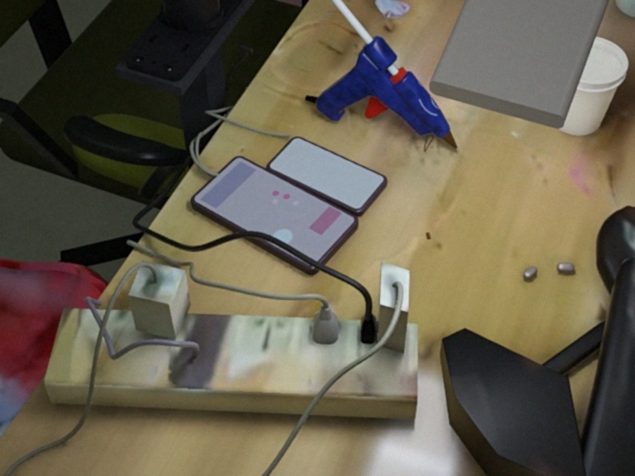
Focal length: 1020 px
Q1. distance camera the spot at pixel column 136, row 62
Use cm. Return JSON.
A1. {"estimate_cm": 109.7}

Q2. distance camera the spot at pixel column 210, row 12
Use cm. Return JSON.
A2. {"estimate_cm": 112.2}

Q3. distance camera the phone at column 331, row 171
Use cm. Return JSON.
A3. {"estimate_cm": 100.9}

